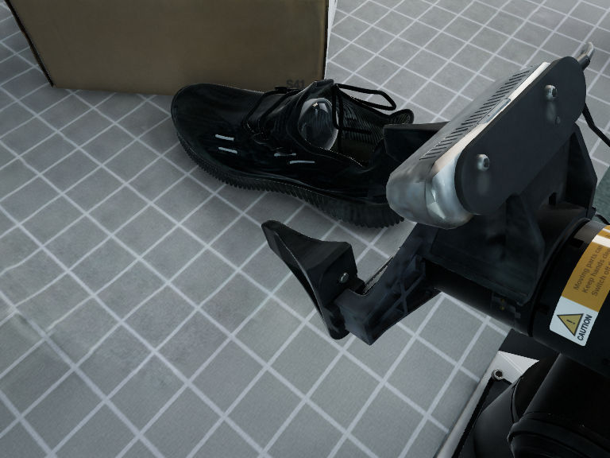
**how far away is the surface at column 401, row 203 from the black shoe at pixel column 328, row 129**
26.5 centimeters.

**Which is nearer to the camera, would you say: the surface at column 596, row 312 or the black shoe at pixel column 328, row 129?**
The surface at column 596, row 312.

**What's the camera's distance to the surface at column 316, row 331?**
38.0 centimeters.

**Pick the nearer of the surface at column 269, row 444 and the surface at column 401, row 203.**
The surface at column 401, row 203.

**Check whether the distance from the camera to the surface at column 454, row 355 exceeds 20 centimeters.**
Yes.

